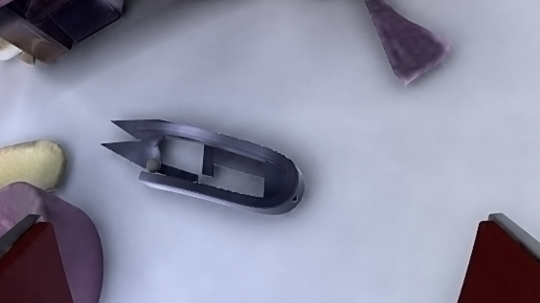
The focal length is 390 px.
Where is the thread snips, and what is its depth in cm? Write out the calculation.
Pixel: (244, 155)
Endpoints: (194, 196), (211, 131)
Size in pixels = √((211 − 194)² + (196 − 131)²) = 67 px
Real size ≈ 2.7 cm
Distance from the camera = focal length × real size / size in pixels = 390 × 2.7 / 67 = 15.7 cm
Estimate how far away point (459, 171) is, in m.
0.123
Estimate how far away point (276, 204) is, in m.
0.133
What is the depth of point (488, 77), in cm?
13.2
